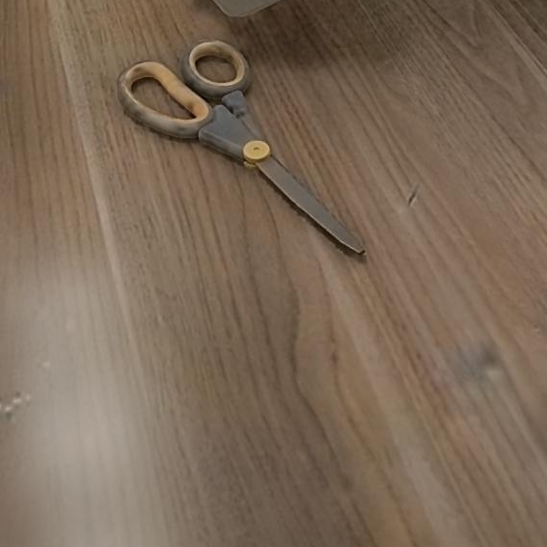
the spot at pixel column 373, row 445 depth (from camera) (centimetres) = 40.6
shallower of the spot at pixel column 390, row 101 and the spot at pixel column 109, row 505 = spot at pixel column 109, row 505
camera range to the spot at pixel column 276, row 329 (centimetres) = 44.4
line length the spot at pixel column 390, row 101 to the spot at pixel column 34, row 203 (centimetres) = 22.2
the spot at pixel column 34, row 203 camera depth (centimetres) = 49.7
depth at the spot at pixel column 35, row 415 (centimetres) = 41.6
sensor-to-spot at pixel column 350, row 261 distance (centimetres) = 46.9
